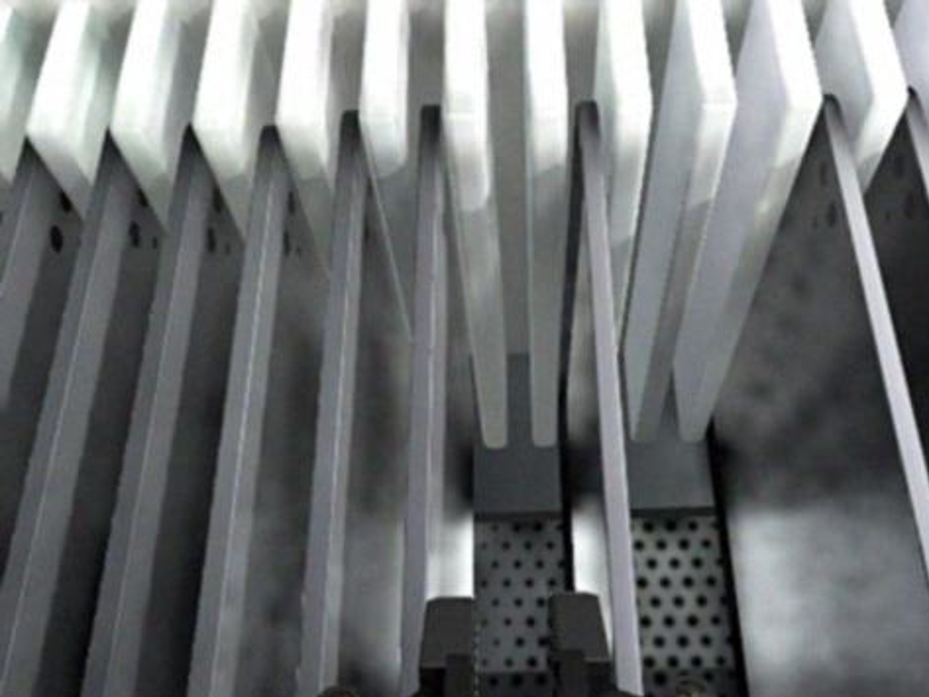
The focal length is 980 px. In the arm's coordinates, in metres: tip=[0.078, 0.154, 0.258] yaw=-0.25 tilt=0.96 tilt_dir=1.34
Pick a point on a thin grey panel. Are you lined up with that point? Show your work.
Thin grey panel: pixel (437, 273)
Spot straight below the gripper: below the picture
Error right in the picture ≈ -0.018 m
Error up in the picture ≈ 0.100 m
Picture right, in the arm's axes = (cos(yaw), sin(yaw)) = (cos(-0.25), sin(-0.25)) = (0.969, -0.247)
Picture up, in the arm's axes = (-sin(yaw), cos(yaw)) = (0.247, 0.969)
Move = error right · picture right + error up · picture up = -0.018 · (0.969, -0.247) + 0.100 · (0.247, 0.969) = (0.007, 0.101) m
Target = tip + move = (0.078, 0.154) + (0.007, 0.101) = (0.085, 0.255) m
Distance to move = √(0.007² + 0.101²) = 0.101 m
Lined up (within 0.02 m)? 0.101 ≥ 0.02, so no
